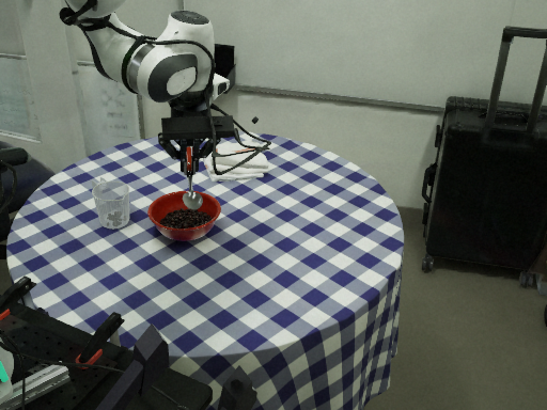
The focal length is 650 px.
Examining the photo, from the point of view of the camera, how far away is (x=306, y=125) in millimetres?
2703

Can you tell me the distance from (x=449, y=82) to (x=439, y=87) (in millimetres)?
38

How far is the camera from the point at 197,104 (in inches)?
48.67

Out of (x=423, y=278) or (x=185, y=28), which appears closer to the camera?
(x=185, y=28)

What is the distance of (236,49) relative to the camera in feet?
8.48

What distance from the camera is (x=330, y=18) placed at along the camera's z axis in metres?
2.44

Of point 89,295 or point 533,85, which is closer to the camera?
point 89,295

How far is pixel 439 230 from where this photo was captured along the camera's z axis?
246.4 centimetres

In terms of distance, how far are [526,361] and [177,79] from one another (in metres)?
1.63

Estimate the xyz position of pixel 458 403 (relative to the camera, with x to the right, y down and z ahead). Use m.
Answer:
(0.574, 0.613, 2.026)

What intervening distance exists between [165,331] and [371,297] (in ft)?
1.35

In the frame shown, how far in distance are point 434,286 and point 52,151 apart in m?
1.65

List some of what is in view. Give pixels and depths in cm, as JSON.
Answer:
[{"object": "clear jug", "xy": [107, 204], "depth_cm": 145.7}, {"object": "red bowl", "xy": [158, 213], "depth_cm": 150.9}, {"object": "black suitcase", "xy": [481, 176], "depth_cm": 231.0}]

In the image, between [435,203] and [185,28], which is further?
[435,203]

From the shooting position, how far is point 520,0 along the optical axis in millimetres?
2249

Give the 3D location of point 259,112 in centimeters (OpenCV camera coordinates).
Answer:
(-6.0, -38.4, 272.3)

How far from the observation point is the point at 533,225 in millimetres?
2361

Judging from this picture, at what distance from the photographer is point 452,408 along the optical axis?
79.07 inches
